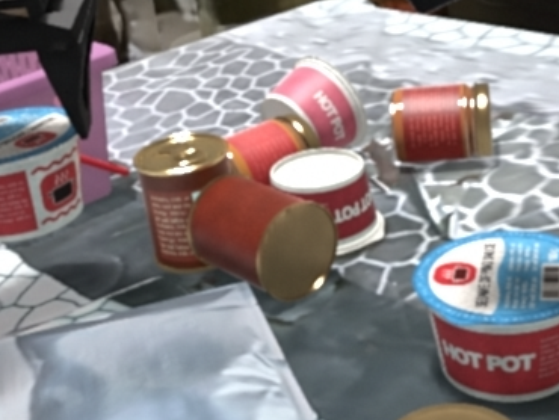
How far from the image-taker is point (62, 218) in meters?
0.557

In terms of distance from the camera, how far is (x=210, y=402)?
17.26 inches

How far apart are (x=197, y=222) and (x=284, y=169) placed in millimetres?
74

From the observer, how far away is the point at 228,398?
1.449ft

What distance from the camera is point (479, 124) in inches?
26.27

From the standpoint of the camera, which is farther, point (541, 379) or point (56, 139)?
point (56, 139)

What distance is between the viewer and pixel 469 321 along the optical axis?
442 mm

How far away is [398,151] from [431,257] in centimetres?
20.0

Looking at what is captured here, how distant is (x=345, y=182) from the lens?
1.963 feet

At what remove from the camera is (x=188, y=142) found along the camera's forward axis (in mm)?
620

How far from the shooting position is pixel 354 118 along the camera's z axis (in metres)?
0.705

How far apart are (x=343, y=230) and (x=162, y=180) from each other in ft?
0.345

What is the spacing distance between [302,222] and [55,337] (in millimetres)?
138

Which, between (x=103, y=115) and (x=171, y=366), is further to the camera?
(x=103, y=115)

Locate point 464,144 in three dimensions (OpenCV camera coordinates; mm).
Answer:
(116, -41, 674)

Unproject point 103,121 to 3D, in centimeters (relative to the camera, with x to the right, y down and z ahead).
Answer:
(-11.5, -5.8, 70.4)

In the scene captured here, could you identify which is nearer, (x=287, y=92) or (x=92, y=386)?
(x=92, y=386)
